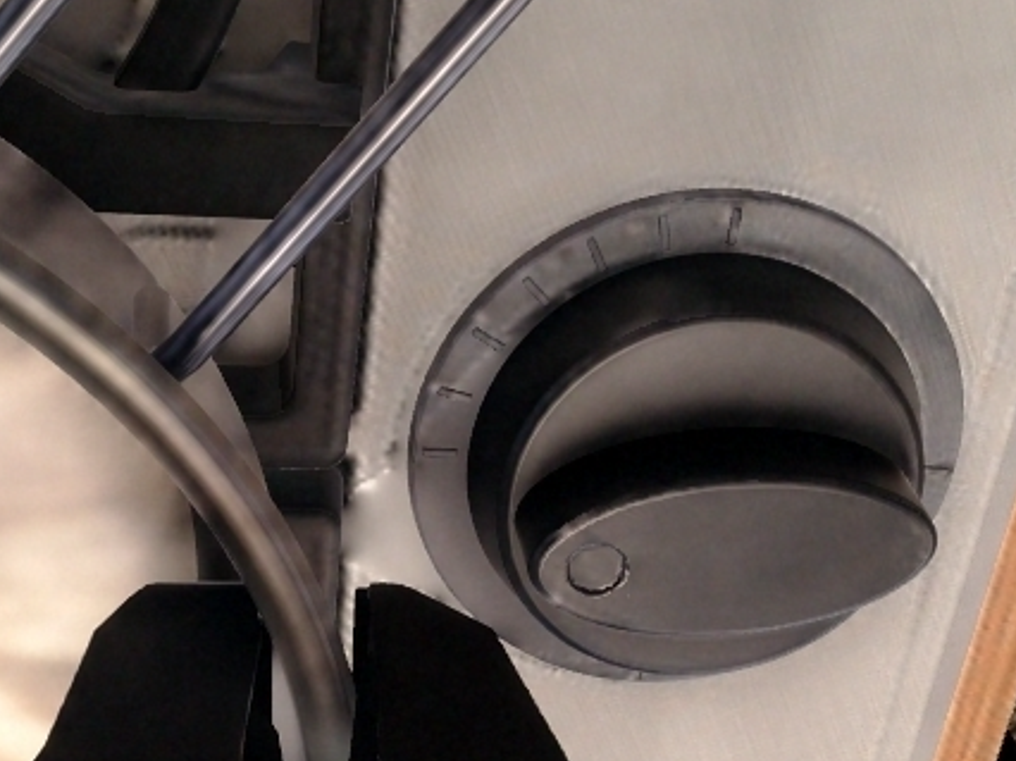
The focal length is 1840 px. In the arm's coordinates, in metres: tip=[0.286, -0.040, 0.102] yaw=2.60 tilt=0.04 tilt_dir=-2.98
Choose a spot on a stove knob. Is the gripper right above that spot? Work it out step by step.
Stove knob: pixel (707, 545)
Where the gripper would land: (267, 259)
Error right in the image ≈ 0.042 m
Error up in the image ≈ -0.021 m
Image right, in the arm's axes = (cos(yaw), sin(yaw)) = (cos(2.60), sin(2.60)) = (-0.857, 0.516)
Image up, in the arm's axes = (-sin(yaw), cos(yaw)) = (-0.516, -0.857)
Move = error right × image right + error up × image up = 0.042 × (-0.857, 0.516) + (-0.021) × (-0.516, -0.857) = (-0.025, 0.040) m
New position = tip + move = (0.286, -0.040) + (-0.025, 0.040) = (0.261, 0.000) m
Length of the move = √((-0.025)² + 0.040²) = 0.047 m
Lined up (within 0.02 m)? 0.047 ≥ 0.02, so no
